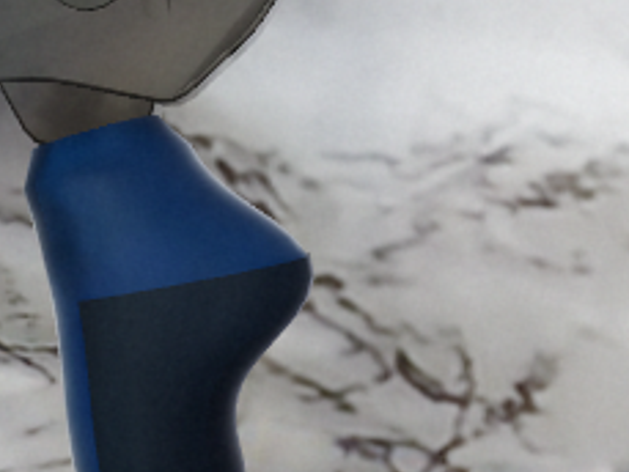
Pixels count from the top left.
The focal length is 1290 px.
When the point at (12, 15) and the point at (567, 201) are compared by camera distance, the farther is the point at (567, 201).
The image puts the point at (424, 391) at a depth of 0.176 m.
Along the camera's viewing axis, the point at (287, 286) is 0.117 m out.
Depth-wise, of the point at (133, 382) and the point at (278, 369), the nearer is the point at (133, 382).
